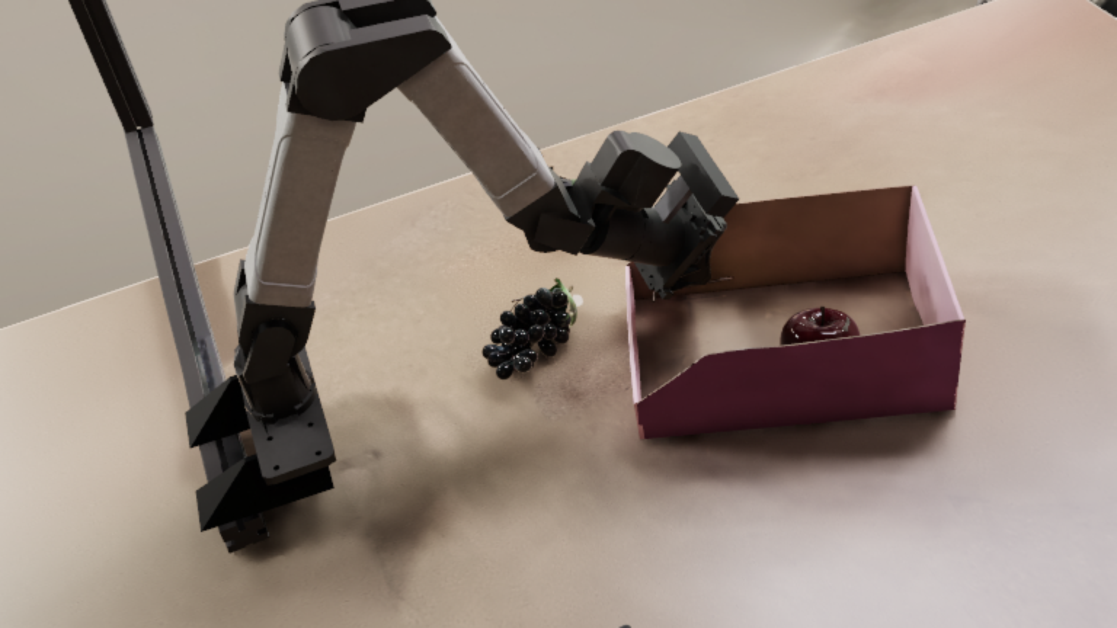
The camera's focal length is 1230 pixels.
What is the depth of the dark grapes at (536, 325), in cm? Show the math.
True size ≈ 11.5 cm
Edge pixels: (484, 356), (575, 303)
Size in pixels = sqrt((575 - 484)^2 + (356 - 303)^2) = 105 px
Distance = focal length * true size / size in pixels = 1230 * 11.5 / 105 = 134.7 cm
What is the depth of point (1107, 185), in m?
1.403
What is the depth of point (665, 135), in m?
1.598
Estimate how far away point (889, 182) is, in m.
1.462
